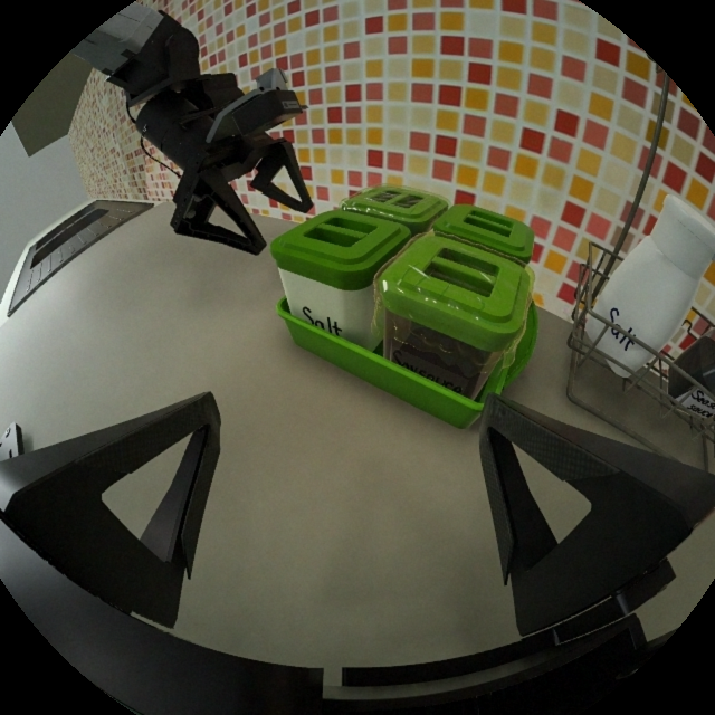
What's the depth to the grey rectangular fixture @ column 101, row 222?
21.9 in
Distance of the grey wire rack @ column 589, row 408 from the lens?
6.7 in
How much distance separates the camera from the soy sauce container @ column 456, row 343?
4.9 in
